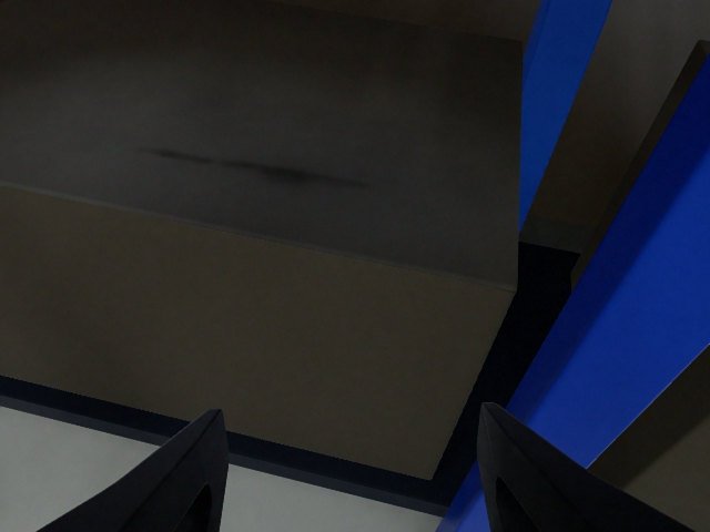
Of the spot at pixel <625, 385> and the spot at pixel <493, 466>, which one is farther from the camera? Between the spot at pixel <493, 466> and the spot at pixel <625, 385>, the more distant from the lens is the spot at pixel <625, 385>.
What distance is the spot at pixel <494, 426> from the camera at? In camera coordinates, the spot at pixel <494, 426> has a depth of 10.0 centimeters.
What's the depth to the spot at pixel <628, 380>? The distance from the camera to the spot at pixel <628, 380> is 29.7 centimeters.
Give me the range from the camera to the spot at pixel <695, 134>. Looking through the camera, the spot at pixel <695, 134> is about 20.5 centimeters away.
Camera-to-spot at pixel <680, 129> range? The spot at pixel <680, 129> lies at roughly 21.8 centimeters from the camera.
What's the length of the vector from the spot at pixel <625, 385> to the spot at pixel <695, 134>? The vector from the spot at pixel <625, 385> to the spot at pixel <695, 134> has a length of 15.3 centimeters.
